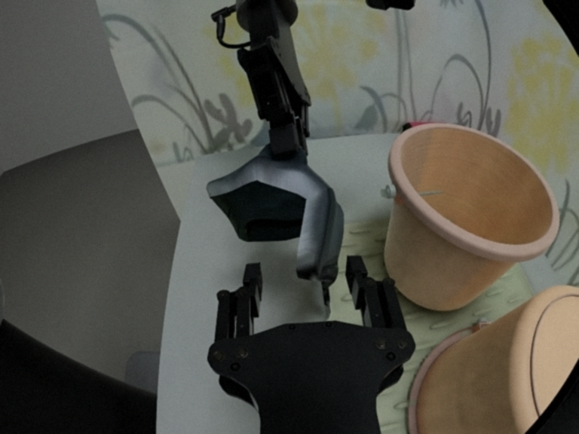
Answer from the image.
Query: From the camera, how far is the spot at (549, 268) in centimeters? Return JSON.
Result: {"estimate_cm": 31.7}
Query: Depth check: is the peach bucket near (433, 191) in front of the spot at (96, 202) from the camera's point of view? Return JSON.
Result: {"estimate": true}
Query: i need the depth for the spot at (370, 323)
I need it in centimeters. Return JSON.
Result: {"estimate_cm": 12.4}
Query: Measure how far the spot at (167, 330) and the peach bucket near (433, 191) are from each other. I need it in centimeters. Return JSON.
Result: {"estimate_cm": 39.5}
Query: How far does the camera sit from the spot at (167, 330) in centimeters? Return JSON.
Result: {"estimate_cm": 31.3}
Query: Is the spot at (284, 279) nearer than 20cm to the camera or not? Return JSON.
Result: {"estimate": false}
Query: Out of the spot at (99, 213) and the spot at (59, 346), which is closer in? Return JSON.
Result: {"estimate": "spot at (59, 346)"}
